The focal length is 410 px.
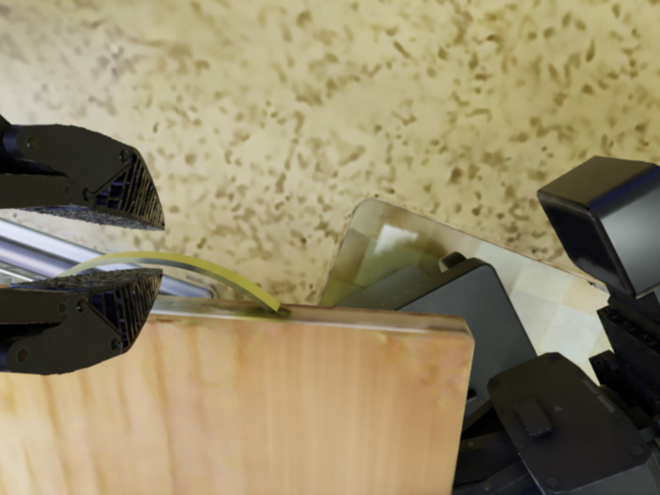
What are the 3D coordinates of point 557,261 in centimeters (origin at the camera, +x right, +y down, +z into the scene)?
(19.8, 1.2, 36.6)

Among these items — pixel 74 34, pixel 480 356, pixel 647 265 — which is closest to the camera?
pixel 647 265

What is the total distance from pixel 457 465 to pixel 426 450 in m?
0.049

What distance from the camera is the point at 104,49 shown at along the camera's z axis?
31.5 cm

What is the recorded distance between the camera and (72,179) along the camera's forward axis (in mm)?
114

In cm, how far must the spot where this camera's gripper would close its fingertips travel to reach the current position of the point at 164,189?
16.1

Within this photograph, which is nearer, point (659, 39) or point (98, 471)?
point (98, 471)

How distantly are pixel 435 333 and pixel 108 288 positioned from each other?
13.0 cm

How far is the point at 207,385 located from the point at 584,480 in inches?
6.60

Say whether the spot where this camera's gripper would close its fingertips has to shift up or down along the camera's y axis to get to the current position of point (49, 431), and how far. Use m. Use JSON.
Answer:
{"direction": "down", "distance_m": 0.100}

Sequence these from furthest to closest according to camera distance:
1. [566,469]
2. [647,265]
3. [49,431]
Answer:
[49,431]
[566,469]
[647,265]

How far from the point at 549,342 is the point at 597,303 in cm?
17.9

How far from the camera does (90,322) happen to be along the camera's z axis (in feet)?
0.409

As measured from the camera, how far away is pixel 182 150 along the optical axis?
331 millimetres

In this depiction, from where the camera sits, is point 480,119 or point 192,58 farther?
point 480,119

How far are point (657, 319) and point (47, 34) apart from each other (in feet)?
1.405

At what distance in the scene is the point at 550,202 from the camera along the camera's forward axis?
0.600 ft

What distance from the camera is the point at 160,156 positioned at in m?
0.331

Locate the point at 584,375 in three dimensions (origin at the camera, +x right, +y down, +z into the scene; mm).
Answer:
(129, 65, 213)

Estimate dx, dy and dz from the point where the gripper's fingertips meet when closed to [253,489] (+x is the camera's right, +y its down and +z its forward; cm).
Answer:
(4.3, 12.8, 2.4)

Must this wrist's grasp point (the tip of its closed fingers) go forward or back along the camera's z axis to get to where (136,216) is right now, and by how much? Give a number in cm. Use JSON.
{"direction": "back", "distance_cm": 4.2}

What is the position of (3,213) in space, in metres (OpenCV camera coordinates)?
(-0.275, -0.028, 0.332)

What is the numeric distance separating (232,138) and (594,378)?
1.402 m

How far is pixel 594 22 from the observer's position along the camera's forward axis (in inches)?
13.08

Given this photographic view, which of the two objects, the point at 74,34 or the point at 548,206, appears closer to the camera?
the point at 548,206

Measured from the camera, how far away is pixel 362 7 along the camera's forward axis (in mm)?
320

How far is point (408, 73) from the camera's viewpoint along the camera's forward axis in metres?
0.331
